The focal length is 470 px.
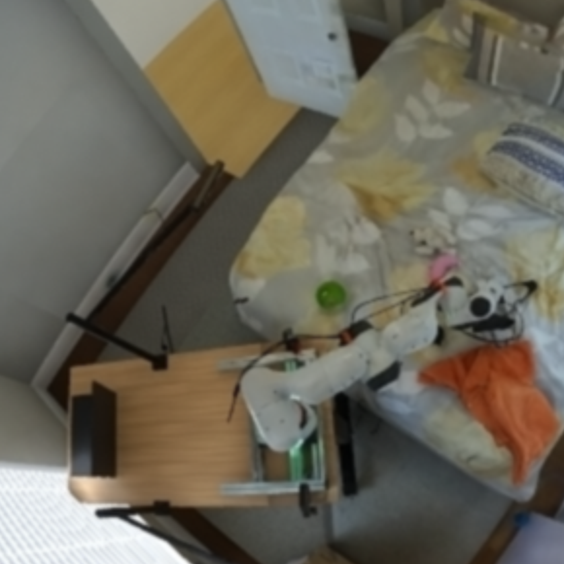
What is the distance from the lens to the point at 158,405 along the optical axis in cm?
180.1

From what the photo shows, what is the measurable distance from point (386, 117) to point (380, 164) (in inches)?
11.57

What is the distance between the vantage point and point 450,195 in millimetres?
1944

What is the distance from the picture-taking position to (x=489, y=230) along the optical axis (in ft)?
6.015

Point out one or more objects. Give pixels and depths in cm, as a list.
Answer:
- grey striped pillow (494,65): 200.7 cm
- orange towel (522,432): 141.5 cm

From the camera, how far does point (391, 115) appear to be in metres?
2.186

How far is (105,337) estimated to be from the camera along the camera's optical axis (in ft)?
4.893

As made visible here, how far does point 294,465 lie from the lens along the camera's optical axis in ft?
5.057

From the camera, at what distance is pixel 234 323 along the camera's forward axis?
2.680 meters

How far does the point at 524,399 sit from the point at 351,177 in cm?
120.5

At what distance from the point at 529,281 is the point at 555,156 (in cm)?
59.0

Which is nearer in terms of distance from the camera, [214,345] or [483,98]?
[483,98]

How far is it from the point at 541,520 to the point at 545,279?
3.669ft

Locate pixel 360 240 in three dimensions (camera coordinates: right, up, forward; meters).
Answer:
(0.328, 0.178, 1.958)

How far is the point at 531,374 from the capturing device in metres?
1.520

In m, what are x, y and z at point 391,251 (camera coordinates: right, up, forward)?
(0.449, 0.129, 1.905)

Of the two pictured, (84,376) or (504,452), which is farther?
(84,376)

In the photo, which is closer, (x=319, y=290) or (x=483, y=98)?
(x=319, y=290)
